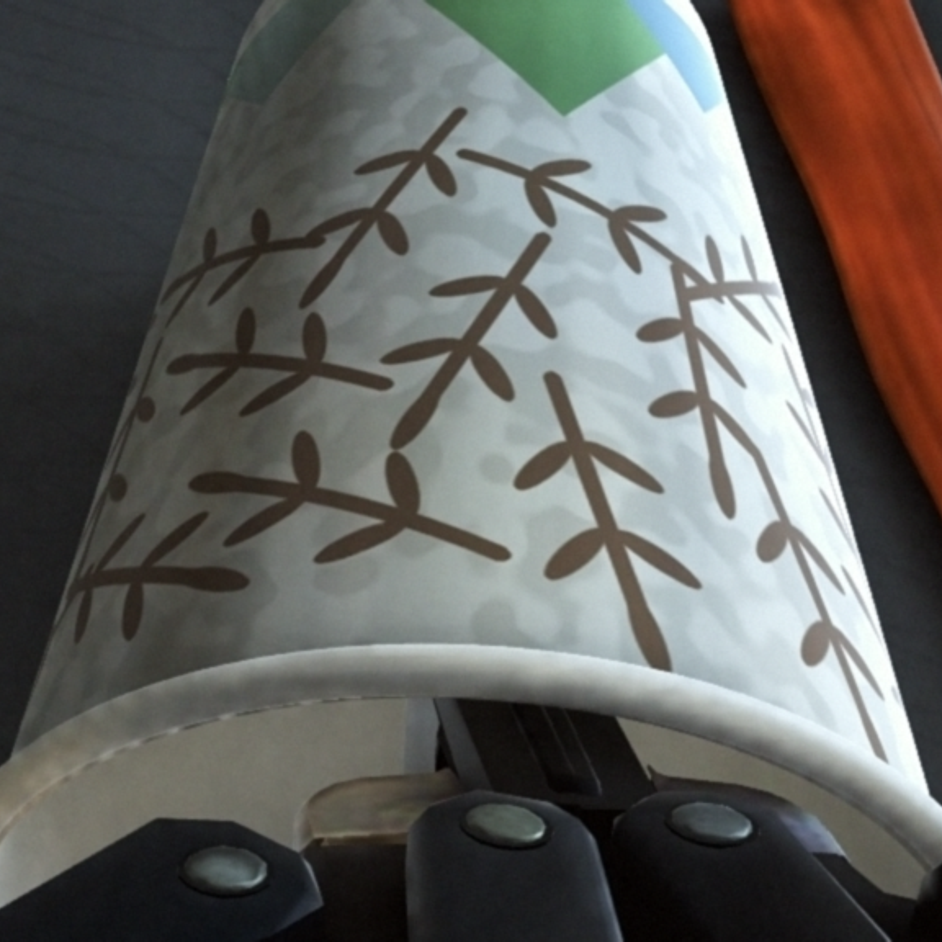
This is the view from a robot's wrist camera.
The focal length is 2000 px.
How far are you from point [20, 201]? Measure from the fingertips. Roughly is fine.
Roughly 13 centimeters
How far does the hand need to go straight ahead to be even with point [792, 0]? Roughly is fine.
Roughly 14 centimeters
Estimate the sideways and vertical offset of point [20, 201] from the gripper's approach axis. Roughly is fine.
4 centimeters left and 2 centimeters up
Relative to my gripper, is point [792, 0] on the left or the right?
Right
